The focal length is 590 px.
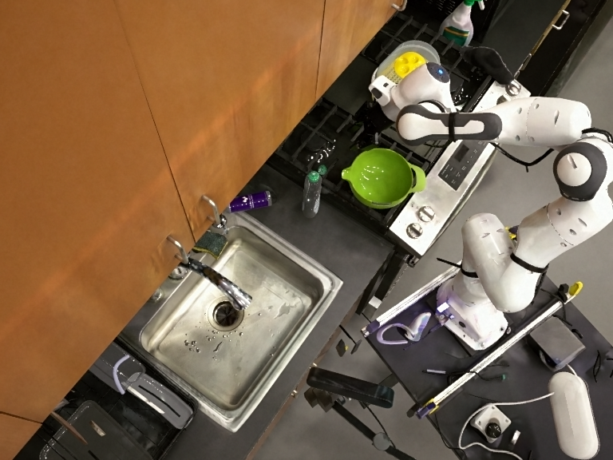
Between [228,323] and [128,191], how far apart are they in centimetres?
106.3

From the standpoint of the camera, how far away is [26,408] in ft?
3.39

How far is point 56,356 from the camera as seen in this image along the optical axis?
3.338 ft

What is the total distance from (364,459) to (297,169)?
128.1 centimetres

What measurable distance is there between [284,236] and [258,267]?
165 millimetres

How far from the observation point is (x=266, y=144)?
1.32 m

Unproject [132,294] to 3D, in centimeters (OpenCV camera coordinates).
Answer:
(-33.7, 12.5, 114.8)

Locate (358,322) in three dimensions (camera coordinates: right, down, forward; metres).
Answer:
(0.233, 0.412, 2.639)

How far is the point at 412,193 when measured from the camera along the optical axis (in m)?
1.86

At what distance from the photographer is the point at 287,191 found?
6.286ft

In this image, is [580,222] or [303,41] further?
[580,222]

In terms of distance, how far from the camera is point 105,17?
2.124ft

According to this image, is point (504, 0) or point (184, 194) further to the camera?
point (504, 0)

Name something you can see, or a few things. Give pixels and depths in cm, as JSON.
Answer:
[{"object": "grate", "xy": [347, 120], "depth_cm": 191.0}, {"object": "grey box", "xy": [563, 346], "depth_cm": 167.6}, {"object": "cabinet door", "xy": [342, 15], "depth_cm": 126.0}, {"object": "clear dish soap bottle", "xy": [314, 183], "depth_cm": 170.5}, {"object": "green mixing bowl", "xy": [375, 176], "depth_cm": 182.3}]

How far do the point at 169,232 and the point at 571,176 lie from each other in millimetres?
806

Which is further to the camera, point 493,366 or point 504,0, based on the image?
point 504,0

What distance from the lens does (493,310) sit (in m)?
1.66

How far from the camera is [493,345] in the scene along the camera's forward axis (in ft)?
5.68
